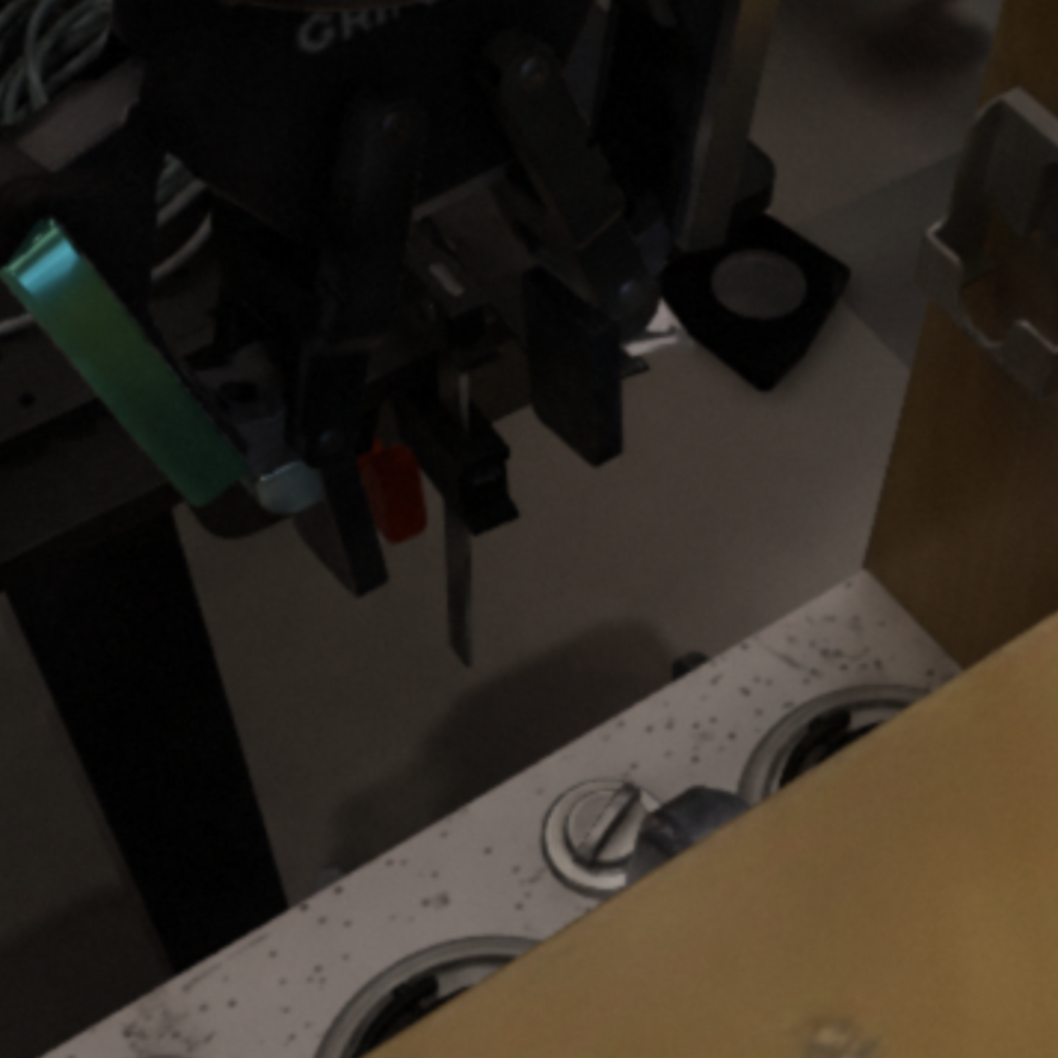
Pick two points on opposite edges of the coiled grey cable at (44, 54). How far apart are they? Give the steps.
Real size ≈ 3.7 cm
Endpoints: (5, 9), (67, 79)
Apparent size = √((67 - 5)² + (79 - 9)²) = 94 px
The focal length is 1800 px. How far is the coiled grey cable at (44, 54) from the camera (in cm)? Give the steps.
Depth = focal length × real size / apparent size = 1800 × 3.7 / 94 = 70.9 cm
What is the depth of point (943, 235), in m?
0.623
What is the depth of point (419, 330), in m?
0.697
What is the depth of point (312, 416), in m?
0.287
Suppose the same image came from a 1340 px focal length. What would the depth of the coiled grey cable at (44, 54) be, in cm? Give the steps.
Depth = focal length × real size / apparent size = 1340 × 3.7 / 94 = 52.7 cm
